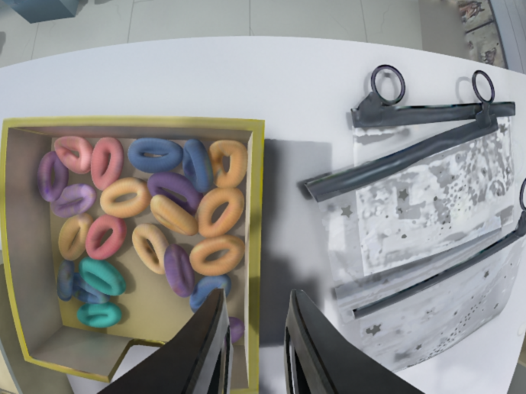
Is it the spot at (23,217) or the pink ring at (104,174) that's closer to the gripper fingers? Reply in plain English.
closer: the pink ring at (104,174)
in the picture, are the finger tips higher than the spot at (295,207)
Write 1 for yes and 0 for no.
0.
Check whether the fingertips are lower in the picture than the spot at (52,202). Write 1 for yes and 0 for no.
1.
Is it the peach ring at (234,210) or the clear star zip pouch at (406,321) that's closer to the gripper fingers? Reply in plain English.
closer: the peach ring
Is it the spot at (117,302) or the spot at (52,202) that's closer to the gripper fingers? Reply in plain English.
closer: the spot at (117,302)
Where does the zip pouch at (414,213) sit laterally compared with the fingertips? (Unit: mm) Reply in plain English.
About 83 mm to the right, I think.
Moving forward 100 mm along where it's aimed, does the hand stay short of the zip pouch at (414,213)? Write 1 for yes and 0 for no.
0
